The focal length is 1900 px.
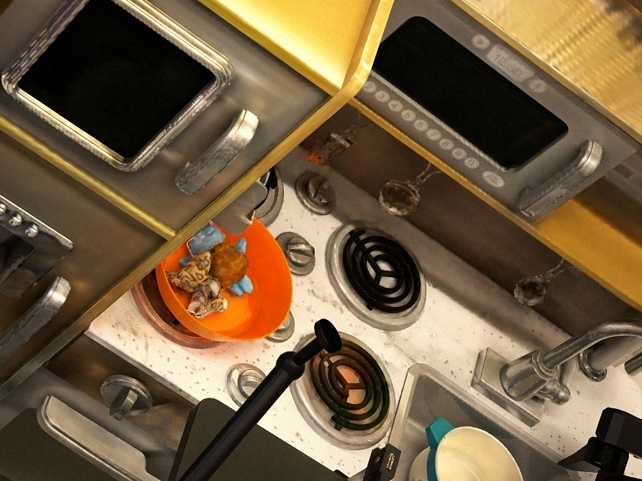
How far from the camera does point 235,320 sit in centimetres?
193.3

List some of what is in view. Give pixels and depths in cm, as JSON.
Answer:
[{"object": "hanging round utensil", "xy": [401, 192], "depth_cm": 208.1}, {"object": "hob knob", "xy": [297, 247], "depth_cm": 203.7}, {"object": "oven knob", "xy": [119, 403], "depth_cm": 188.7}, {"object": "hanging spatula", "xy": [346, 143], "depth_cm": 204.4}, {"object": "leopard spotted stuffed animal", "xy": [201, 296], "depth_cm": 189.5}, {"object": "tap spout", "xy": [588, 338], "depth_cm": 204.7}]

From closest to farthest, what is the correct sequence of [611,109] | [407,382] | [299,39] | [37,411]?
[299,39], [611,109], [37,411], [407,382]

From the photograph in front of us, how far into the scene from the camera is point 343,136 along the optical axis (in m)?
2.035

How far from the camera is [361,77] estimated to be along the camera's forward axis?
153.5cm

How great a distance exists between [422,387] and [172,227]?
0.493m

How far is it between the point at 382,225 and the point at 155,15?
2.217 ft

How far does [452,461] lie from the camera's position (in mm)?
2140

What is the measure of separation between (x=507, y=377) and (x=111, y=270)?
544 mm

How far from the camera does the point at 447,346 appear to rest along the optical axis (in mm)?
2130

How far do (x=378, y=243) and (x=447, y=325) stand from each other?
121mm

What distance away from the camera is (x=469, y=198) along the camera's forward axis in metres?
2.142

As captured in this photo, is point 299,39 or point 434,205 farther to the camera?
point 434,205

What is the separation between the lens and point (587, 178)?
6.100ft

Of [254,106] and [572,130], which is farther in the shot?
[572,130]

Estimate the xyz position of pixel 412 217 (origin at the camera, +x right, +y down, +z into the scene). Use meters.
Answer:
(0.106, -0.026, 2.186)

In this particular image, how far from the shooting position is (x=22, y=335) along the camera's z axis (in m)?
1.827

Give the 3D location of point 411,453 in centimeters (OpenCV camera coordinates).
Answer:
(10.1, 23.8, 211.4)
